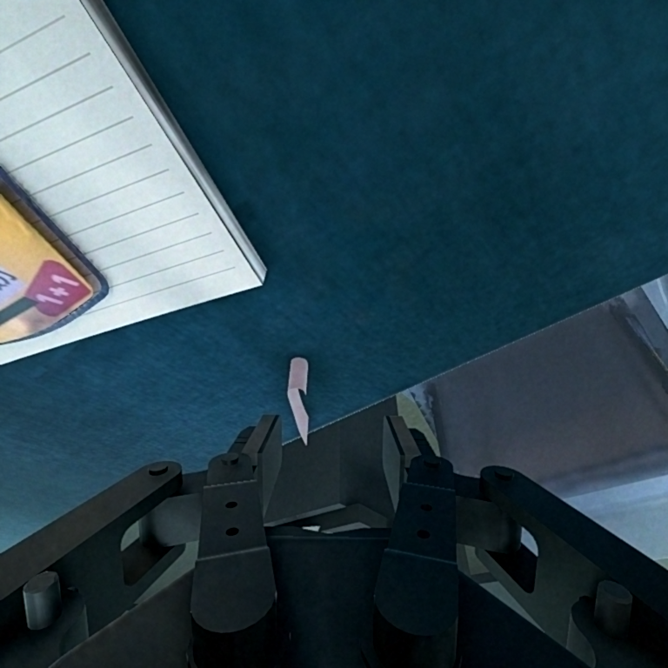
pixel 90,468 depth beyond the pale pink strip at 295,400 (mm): 93
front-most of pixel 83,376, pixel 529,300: pixel 529,300
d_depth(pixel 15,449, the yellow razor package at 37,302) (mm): 129
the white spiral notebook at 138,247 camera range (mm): 148
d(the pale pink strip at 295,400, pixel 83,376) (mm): 123
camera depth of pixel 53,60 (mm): 105
